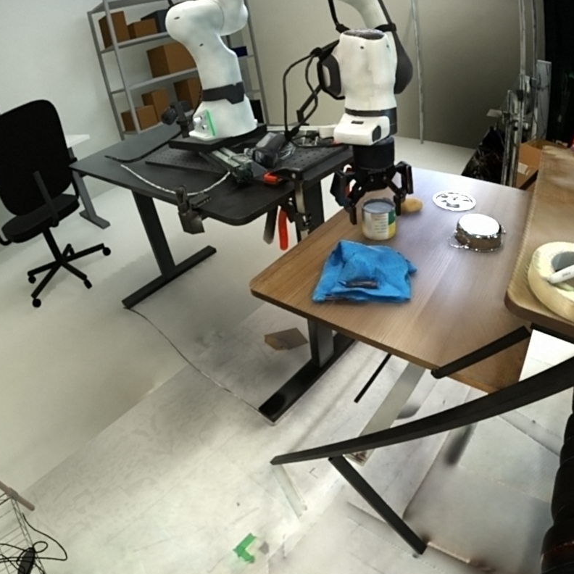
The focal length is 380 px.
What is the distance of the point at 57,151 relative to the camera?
1.652m

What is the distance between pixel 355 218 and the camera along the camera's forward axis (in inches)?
26.68

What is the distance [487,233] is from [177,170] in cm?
81.8

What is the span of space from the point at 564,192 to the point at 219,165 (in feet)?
2.505

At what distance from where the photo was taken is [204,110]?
3.030 feet

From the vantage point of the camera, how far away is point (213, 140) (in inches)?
36.80

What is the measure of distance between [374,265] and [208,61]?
0.683 meters

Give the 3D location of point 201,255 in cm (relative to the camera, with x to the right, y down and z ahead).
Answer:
(-46.8, -17.3, 202.5)

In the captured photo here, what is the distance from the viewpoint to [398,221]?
0.735 meters

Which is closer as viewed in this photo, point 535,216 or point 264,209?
point 535,216

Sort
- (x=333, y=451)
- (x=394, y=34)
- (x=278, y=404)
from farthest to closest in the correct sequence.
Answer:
(x=278, y=404) → (x=333, y=451) → (x=394, y=34)

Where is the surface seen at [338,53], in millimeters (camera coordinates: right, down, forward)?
(89, -384, 534)

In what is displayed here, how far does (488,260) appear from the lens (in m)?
0.592

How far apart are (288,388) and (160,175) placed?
0.802m

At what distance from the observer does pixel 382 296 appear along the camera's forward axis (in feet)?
1.830

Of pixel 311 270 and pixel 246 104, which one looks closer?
pixel 311 270

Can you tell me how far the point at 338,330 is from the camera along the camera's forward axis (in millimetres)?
531
